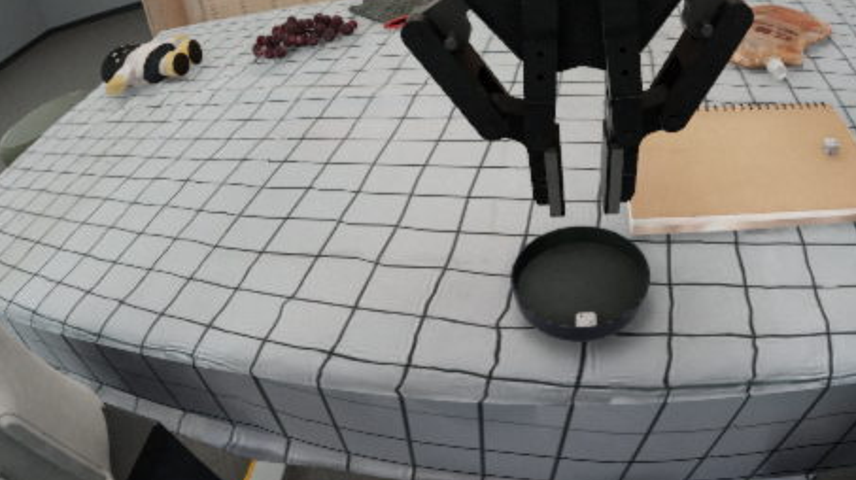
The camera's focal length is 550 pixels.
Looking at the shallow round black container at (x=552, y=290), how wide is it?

approximately 8.3cm

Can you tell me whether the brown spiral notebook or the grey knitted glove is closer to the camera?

the brown spiral notebook

